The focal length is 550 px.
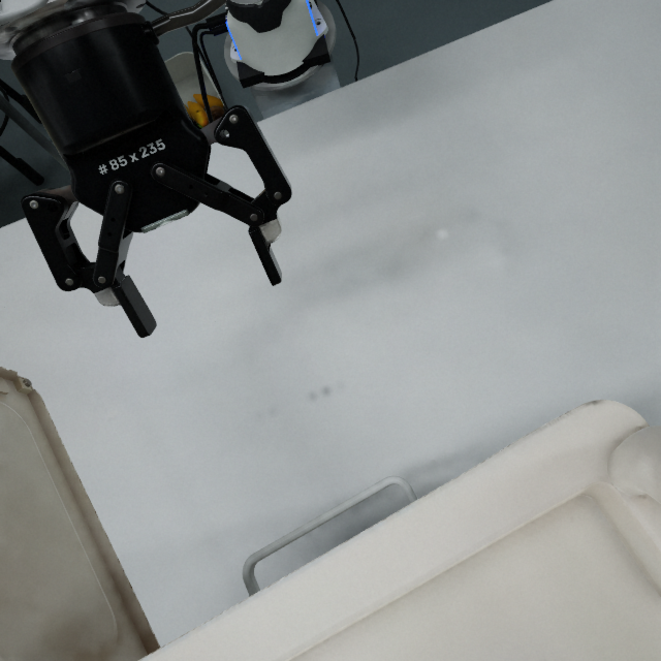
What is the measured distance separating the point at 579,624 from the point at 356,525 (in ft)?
1.485

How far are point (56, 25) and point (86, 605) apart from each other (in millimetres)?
340

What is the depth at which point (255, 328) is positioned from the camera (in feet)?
2.380

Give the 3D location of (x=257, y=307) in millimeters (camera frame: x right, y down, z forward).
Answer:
(-97, -31, 735)

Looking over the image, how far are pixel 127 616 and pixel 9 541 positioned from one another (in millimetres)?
108

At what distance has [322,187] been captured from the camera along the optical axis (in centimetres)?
77.4

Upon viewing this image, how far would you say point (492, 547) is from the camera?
203 mm

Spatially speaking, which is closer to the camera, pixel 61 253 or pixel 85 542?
pixel 61 253

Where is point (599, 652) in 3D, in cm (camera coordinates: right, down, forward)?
(9.1, 10.9, 18.7)

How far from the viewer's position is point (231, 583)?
0.631m

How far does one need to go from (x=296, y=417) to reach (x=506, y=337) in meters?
0.270

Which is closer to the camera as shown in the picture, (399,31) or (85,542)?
(85,542)

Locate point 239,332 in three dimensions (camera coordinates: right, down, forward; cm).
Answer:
(-12.1, 0.2, 72.9)

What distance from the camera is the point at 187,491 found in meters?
0.675

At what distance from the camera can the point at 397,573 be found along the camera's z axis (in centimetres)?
18.3

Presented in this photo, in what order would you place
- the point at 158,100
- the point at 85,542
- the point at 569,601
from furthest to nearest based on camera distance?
the point at 85,542 → the point at 158,100 → the point at 569,601

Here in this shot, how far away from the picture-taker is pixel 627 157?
0.698 meters

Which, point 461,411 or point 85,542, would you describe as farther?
point 461,411

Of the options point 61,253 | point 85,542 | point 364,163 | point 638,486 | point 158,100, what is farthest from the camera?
point 364,163

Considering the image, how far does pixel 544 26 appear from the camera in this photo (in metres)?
0.784

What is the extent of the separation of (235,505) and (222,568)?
70mm

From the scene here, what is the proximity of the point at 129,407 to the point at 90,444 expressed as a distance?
0.069 m

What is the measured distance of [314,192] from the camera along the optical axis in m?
0.774
